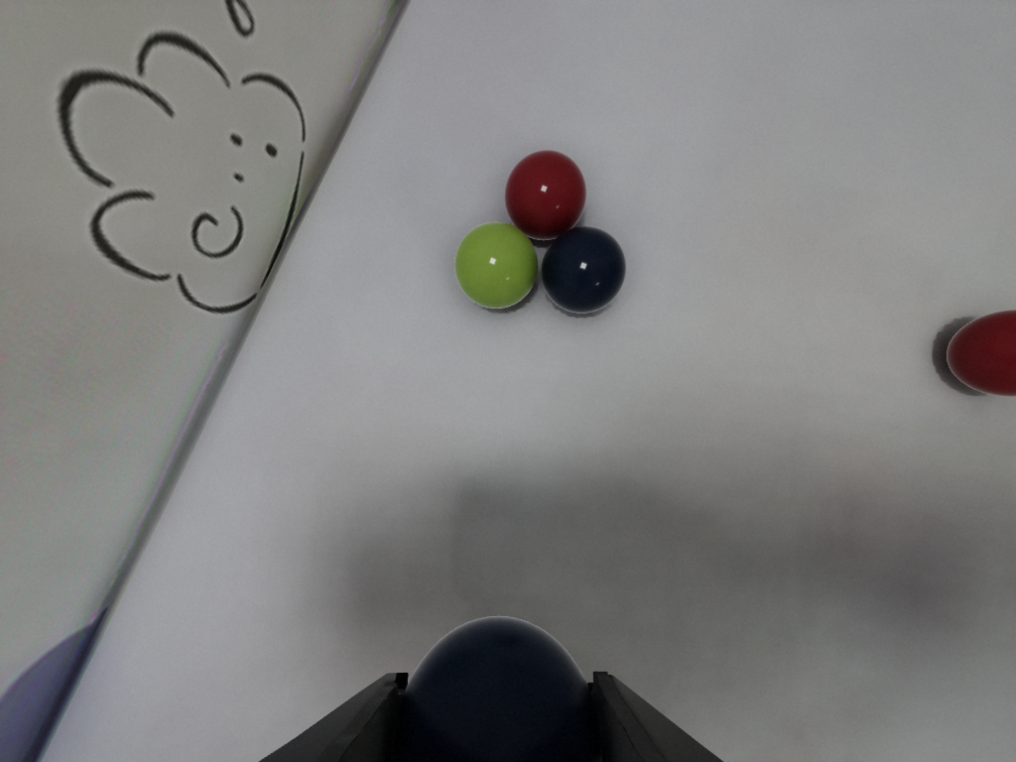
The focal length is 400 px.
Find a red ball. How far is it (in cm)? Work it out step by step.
Position in the image: (560, 199)
Edges: (504, 194), (586, 194)
Size in pixels = 586 − 504 = 82 px
True size ≈ 3.4 cm
Distance = focal length × true size ÷ size in pixels = 400 × 3.4 ÷ 82 = 16.6 cm
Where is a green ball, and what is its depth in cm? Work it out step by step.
Position in the image: (495, 277)
Edges: (496, 221), (496, 308)
Size in pixels = 308 − 221 = 87 px
True size ≈ 3.5 cm
Distance = focal length × true size ÷ size in pixels = 400 × 3.5 ÷ 87 = 16.1 cm
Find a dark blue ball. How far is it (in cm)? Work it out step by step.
Position in the image: (580, 253)
Edges: (583, 226), (583, 313)
Size in pixels = 313 − 226 = 87 px
True size ≈ 3.5 cm
Distance = focal length × true size ÷ size in pixels = 400 × 3.5 ÷ 87 = 16.1 cm
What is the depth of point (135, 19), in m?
0.12
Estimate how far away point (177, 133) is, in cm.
13.8
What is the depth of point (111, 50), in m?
0.12
